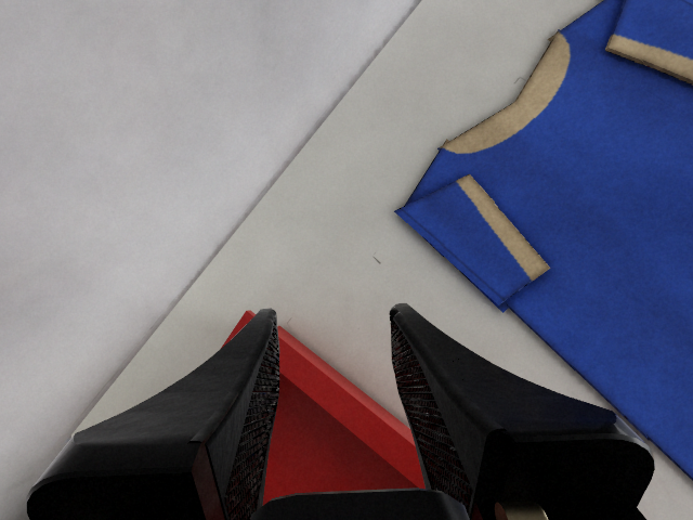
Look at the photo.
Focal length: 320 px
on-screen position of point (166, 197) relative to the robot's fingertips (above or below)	above
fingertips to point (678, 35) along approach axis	0.220 meters
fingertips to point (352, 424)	0.157 meters
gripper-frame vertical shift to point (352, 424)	0.137 meters down
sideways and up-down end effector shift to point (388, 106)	0.064 meters right, then 0.090 meters up
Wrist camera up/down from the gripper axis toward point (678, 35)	up
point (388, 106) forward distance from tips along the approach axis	0.265 meters
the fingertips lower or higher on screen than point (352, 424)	higher
